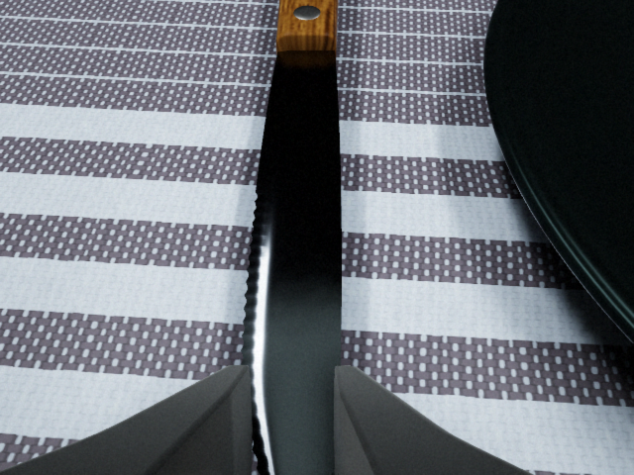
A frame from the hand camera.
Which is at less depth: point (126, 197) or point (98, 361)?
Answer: Of the two, point (126, 197) and point (98, 361), the one nearest the camera is point (98, 361).
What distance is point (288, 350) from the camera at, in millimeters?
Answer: The distance from the camera to point (288, 350) is 88 mm.
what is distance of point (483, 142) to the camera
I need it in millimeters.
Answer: Along the camera's viewing axis, point (483, 142) is 138 mm out.
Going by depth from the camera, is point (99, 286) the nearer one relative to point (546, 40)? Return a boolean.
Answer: true
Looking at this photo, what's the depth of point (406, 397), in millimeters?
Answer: The camera is separated from point (406, 397) by 99 mm.
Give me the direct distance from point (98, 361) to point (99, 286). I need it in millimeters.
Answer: Point (98, 361) and point (99, 286) sit about 16 mm from each other.
